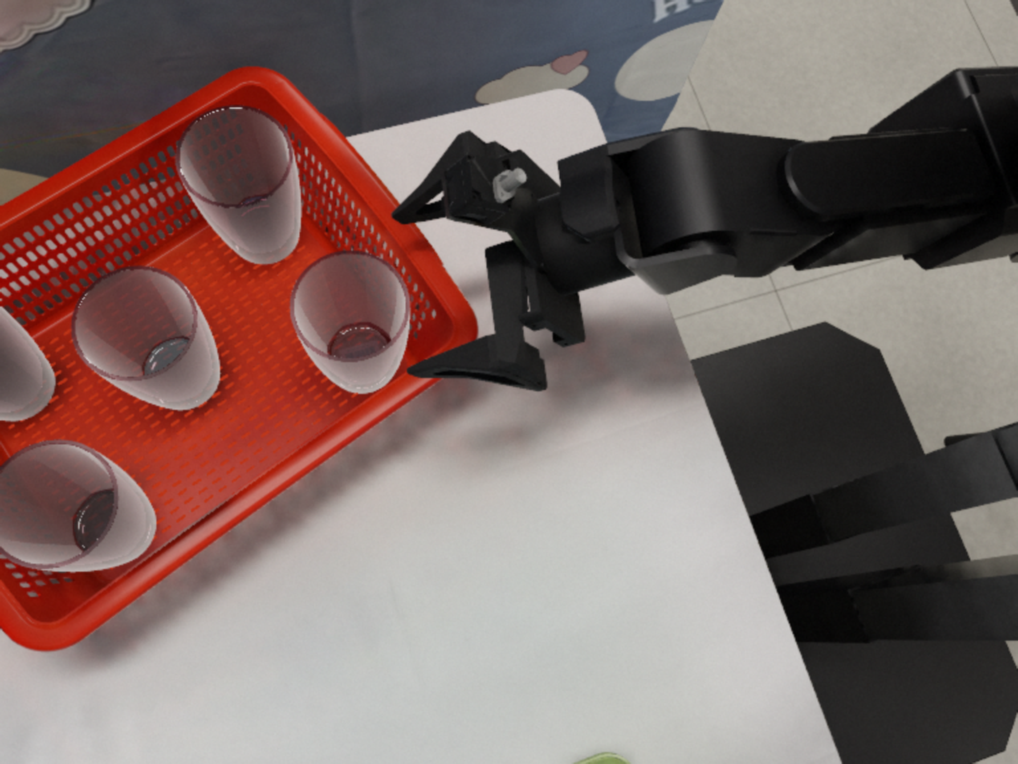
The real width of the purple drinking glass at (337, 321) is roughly 74 millimeters.
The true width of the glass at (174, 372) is 74 millimeters.
